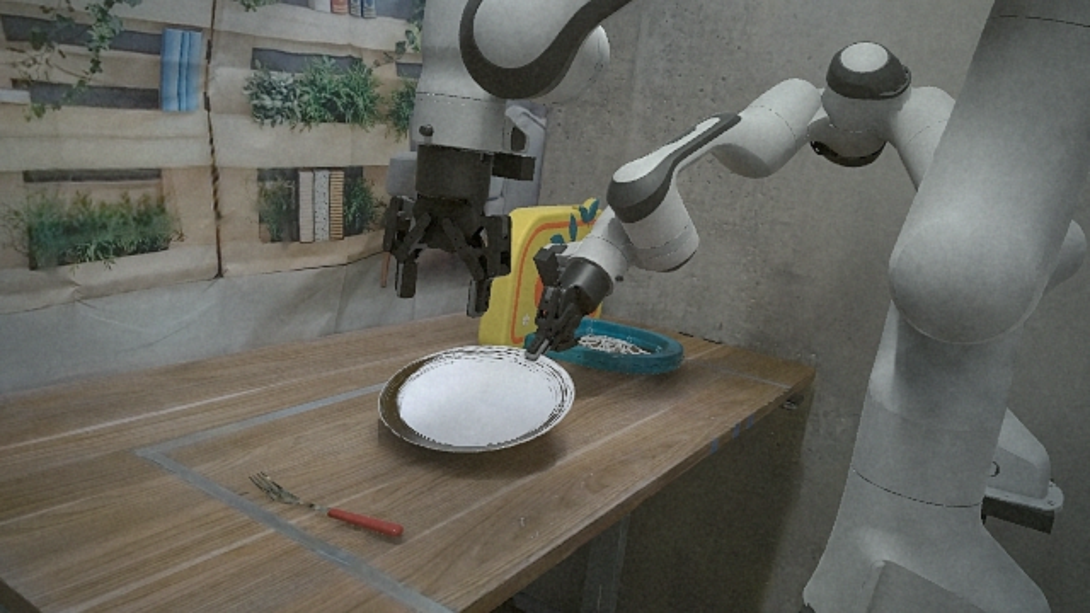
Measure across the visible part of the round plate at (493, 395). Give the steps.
True size: about 26.2 cm
Edge pixels: (378, 399), (573, 399)
Apparent size = 573 - 378 = 195 px
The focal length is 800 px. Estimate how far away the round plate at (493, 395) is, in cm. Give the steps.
Depth = focal length * true size / apparent size = 800 * 26.2 / 195 = 107.5 cm
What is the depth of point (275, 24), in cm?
129.7
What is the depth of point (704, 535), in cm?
193.8
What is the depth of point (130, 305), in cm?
118.8
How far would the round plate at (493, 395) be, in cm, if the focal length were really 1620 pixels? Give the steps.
Depth = focal length * true size / apparent size = 1620 * 26.2 / 195 = 217.7 cm
